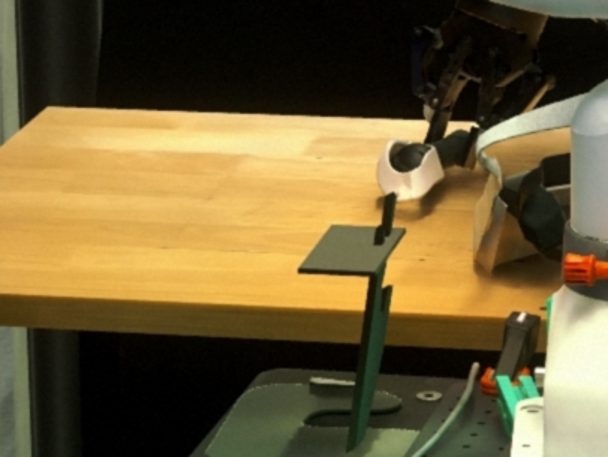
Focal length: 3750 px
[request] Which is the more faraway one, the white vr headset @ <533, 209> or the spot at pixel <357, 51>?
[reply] The farther one is the spot at pixel <357, 51>.
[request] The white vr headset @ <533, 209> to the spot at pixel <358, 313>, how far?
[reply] Just about 0.16 m.
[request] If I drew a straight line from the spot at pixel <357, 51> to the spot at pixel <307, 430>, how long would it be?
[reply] Roughly 1.13 m in a straight line.
